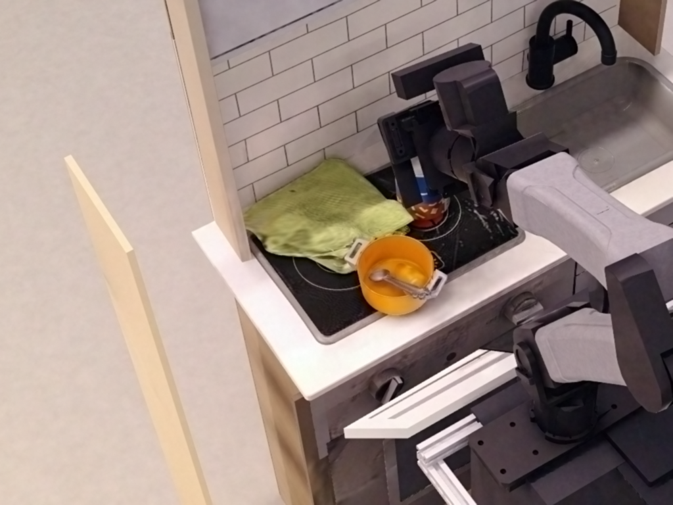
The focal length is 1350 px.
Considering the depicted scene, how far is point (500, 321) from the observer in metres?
1.595

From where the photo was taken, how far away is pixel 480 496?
1555 mm

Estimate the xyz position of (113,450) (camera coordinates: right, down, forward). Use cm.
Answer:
(-36.9, 32.7, 224.0)

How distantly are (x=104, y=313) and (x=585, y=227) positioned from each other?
1.455 m

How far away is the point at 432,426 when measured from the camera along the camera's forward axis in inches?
65.98

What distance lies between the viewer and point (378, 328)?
151.3 cm

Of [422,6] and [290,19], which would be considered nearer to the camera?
[290,19]

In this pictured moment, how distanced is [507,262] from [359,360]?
0.214m

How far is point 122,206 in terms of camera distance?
258.2cm

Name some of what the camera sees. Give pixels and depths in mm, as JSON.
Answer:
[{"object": "oven knob", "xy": [378, 386], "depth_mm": 1520}, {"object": "tap spout", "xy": [606, 47], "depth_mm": 1609}, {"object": "grey utensil", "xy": [376, 274], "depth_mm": 1546}]

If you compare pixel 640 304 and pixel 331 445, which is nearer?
pixel 640 304

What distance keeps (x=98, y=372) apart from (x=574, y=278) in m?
1.016

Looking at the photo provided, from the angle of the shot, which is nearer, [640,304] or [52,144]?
[640,304]

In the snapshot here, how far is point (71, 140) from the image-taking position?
2705mm

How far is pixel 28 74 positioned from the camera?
2.838 meters

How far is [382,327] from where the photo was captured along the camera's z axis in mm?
1514

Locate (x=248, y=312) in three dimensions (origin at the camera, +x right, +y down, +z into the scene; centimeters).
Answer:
(-10.0, 6.9, 154.2)

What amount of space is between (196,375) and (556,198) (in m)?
1.271
